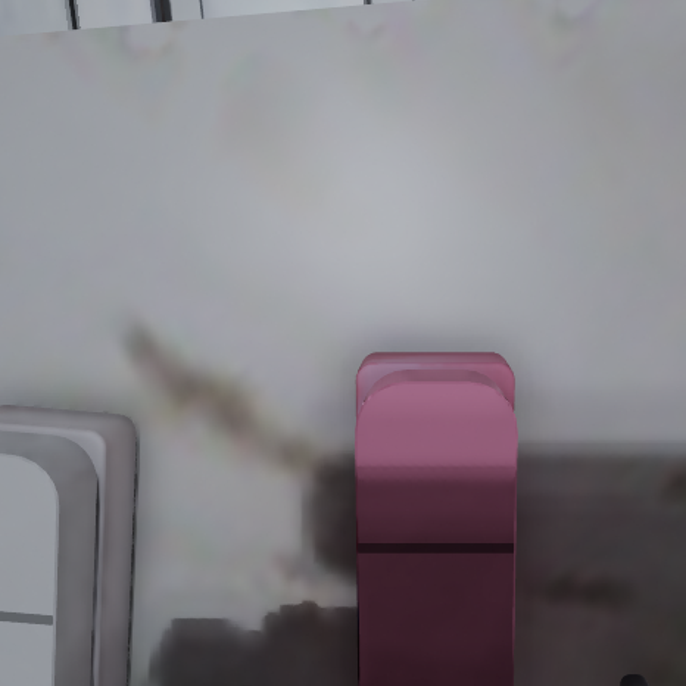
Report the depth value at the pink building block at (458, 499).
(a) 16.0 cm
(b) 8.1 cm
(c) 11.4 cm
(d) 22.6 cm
(a) 16.0 cm
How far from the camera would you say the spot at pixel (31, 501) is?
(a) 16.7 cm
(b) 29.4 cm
(a) 16.7 cm
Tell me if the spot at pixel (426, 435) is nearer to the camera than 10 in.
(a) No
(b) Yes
(b) Yes
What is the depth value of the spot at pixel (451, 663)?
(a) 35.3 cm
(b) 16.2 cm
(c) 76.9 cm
(b) 16.2 cm
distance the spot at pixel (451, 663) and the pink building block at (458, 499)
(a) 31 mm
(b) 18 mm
(a) 31 mm
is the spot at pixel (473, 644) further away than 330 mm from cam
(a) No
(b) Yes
(a) No
